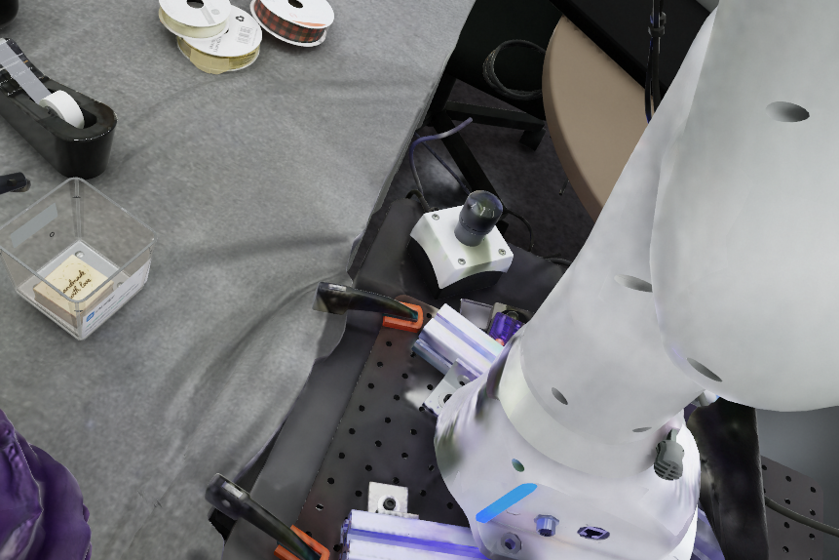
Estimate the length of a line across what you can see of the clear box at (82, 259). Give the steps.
Physical size ≈ 11.9 cm
Endpoints: (20, 212), (132, 297)
Apparent size = √((132 - 20)² + (297 - 212)²) = 141 px
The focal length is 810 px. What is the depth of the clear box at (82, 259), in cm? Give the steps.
Distance from the camera = focal length × physical size / apparent size = 810 × 11.9 / 141 = 68.4 cm
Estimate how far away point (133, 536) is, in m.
0.637
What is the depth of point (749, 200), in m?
0.313
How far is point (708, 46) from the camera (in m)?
0.332
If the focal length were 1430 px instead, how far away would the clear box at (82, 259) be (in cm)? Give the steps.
Distance from the camera = focal length × physical size / apparent size = 1430 × 11.9 / 141 = 120.7 cm
